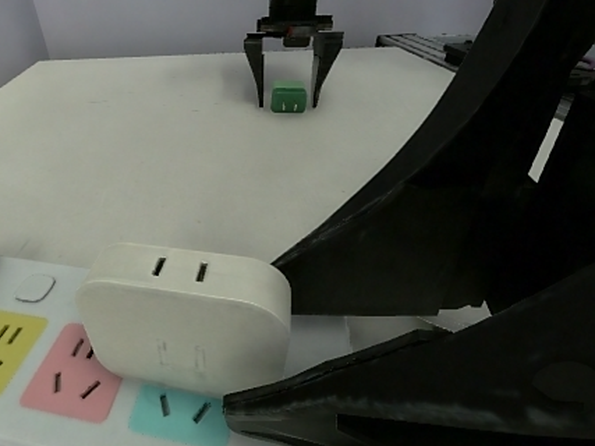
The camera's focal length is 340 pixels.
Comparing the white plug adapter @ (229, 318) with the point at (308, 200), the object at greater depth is the point at (308, 200).
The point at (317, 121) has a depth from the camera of forty centimetres.
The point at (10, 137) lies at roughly thirty centimetres from the camera.
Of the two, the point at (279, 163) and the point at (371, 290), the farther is the point at (279, 163).
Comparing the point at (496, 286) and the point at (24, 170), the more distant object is the point at (24, 170).
